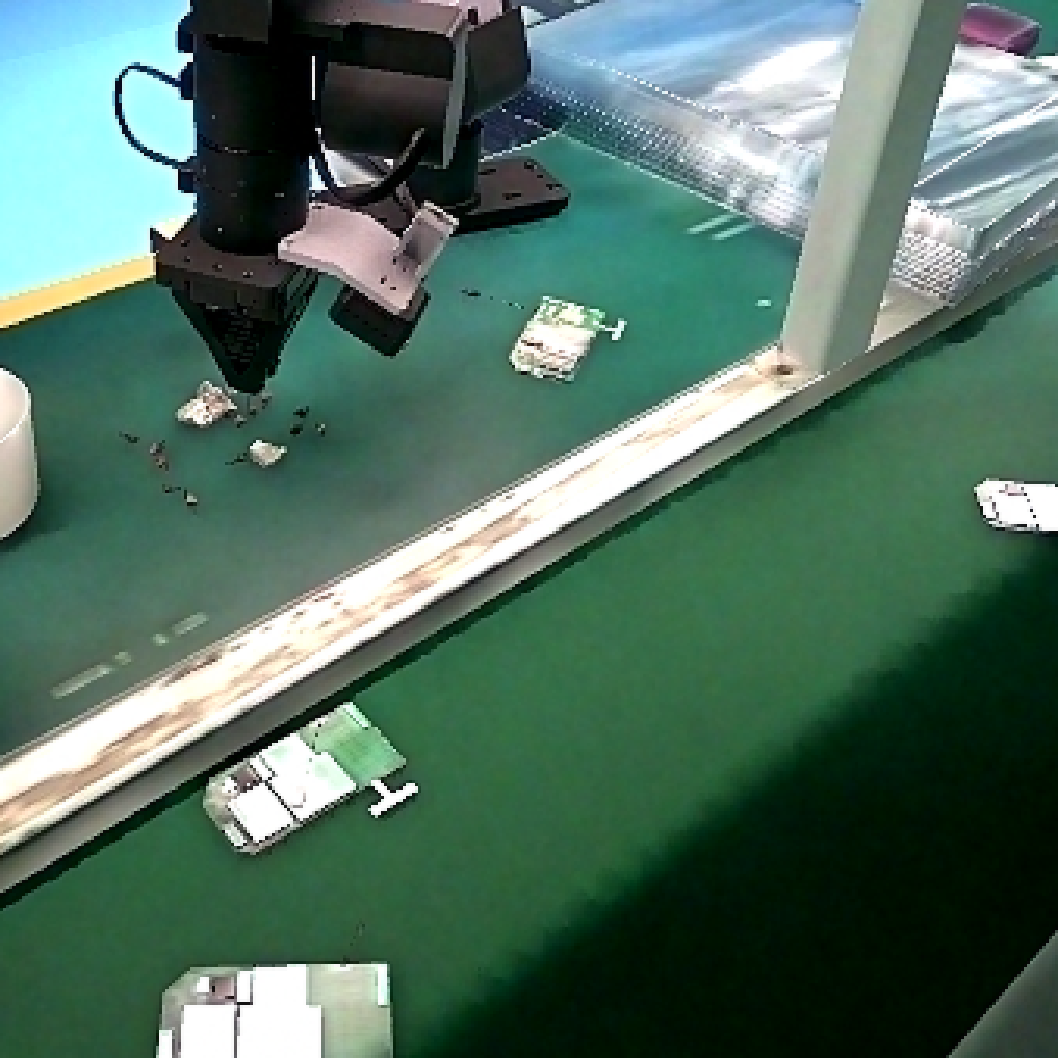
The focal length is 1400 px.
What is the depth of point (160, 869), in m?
0.598
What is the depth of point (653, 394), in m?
0.866
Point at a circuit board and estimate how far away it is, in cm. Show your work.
Location: (251, 816)
Edge pixels: (222, 836), (389, 744)
Size in pixels = √((389 − 222)² + (836 − 744)²) = 191 px
True size ≈ 9.0 cm
Depth = focal length × true size / size in pixels = 1400 × 9.0 / 191 = 66.0 cm
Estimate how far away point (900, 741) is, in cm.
67.7
